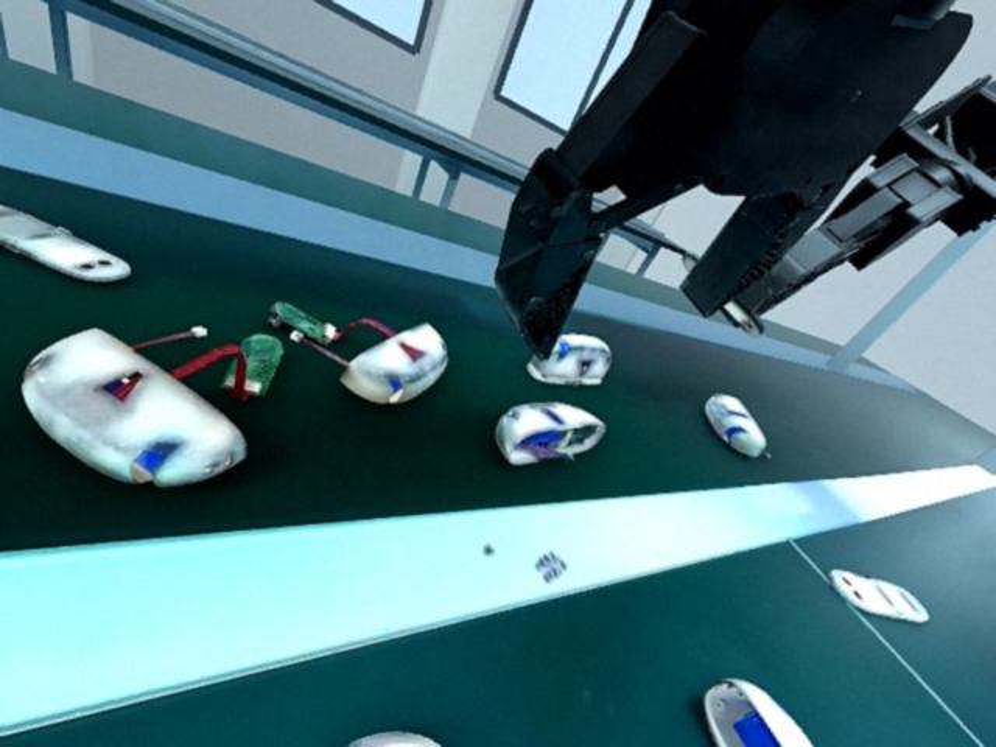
gripper aperture needed for the white shell @ [520, 424]? A rough figure will do.
Roughly 4 cm.
Report the depth value at the white strip @ [308, 592]. A rough figure will do.
Roughly 16 cm.
Checking: how far is the white shell @ [520, 424] from my camera right now? A rough figure will do.
Roughly 26 cm.
what's the real distance the white cover @ [886, 592] to the white shell @ [520, 424]
A rough figure will do.
Roughly 34 cm.
